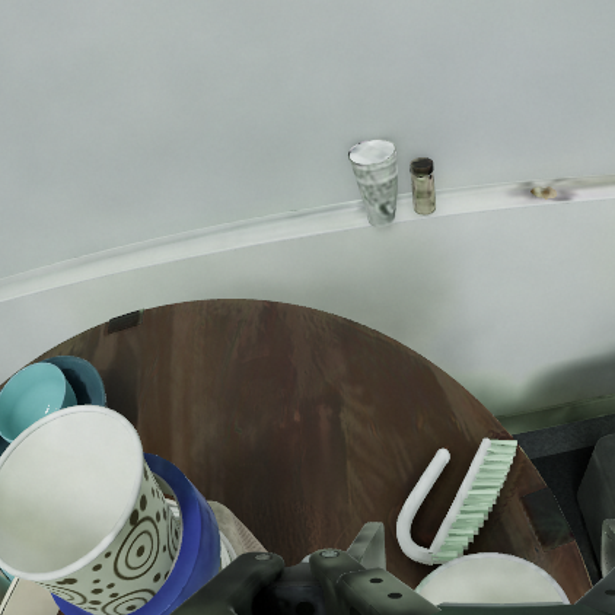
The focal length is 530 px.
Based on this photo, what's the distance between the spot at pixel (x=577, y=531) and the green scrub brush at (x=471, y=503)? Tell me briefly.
47.0in
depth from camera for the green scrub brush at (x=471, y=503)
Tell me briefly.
Approximately 14.1in.
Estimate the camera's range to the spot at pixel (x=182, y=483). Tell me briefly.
Somewhere near 9.8in.
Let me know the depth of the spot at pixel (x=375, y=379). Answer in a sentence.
That's 19.2in.
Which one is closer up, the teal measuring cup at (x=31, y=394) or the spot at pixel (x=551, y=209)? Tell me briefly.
Going with the teal measuring cup at (x=31, y=394).
